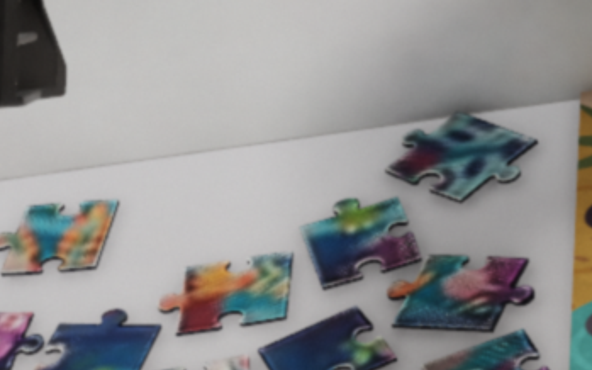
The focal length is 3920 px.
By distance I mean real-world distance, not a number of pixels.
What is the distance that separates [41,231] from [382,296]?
17.2cm

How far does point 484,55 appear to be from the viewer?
65.89 inches

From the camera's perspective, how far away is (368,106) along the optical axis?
1694 mm

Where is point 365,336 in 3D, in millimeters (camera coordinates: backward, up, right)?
(-1577, -61, 28)

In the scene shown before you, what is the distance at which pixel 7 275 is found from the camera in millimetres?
1668

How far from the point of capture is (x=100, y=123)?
5.610ft

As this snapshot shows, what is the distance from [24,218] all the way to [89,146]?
0.046 metres

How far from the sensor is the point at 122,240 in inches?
65.79

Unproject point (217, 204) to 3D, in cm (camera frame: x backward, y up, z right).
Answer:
(-167.7, -0.8, -3.3)

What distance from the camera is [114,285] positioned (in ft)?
5.397

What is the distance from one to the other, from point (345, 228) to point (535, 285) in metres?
0.098

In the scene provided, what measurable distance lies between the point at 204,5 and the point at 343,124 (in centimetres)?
8.4

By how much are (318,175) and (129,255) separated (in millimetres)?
88

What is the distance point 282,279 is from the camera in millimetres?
1618

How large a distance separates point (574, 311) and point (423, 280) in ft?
0.233

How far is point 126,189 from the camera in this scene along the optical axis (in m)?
1.702

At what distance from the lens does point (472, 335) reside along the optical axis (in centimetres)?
156.3

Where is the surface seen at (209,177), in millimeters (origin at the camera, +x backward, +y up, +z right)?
(-1695, 3, -37)
